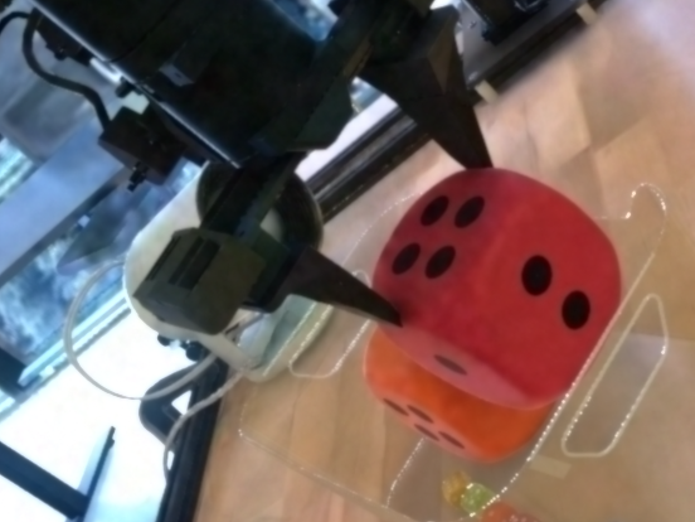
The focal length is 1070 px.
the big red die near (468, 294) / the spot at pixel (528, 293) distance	2.8cm.
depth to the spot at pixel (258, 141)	39.1cm.
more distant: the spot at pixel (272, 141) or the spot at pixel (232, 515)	The spot at pixel (232, 515).
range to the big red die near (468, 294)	42.2cm.
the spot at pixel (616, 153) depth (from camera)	69.8cm.
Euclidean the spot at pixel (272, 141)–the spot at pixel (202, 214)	38.9cm.
